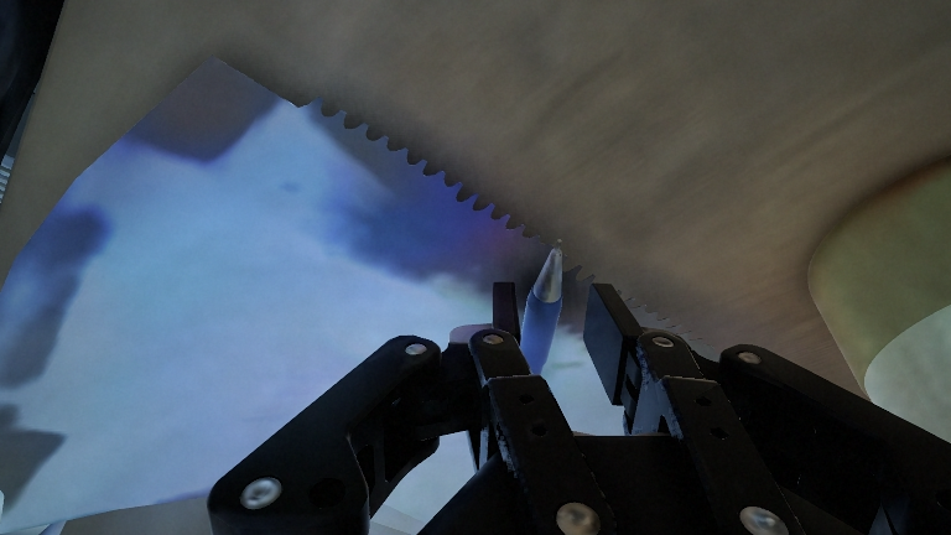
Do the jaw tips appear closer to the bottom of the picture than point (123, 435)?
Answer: no
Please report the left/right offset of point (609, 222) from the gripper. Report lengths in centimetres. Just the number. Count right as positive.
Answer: 2.4
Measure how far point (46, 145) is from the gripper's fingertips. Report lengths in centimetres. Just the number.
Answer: 16.3
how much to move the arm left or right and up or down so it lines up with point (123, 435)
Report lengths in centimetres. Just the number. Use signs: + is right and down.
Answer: -15.7, 5.5
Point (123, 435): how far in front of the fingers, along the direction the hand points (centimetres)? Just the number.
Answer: 0.8
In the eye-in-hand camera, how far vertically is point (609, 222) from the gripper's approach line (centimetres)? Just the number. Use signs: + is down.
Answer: -2.4
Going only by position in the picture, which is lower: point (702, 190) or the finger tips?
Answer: the finger tips
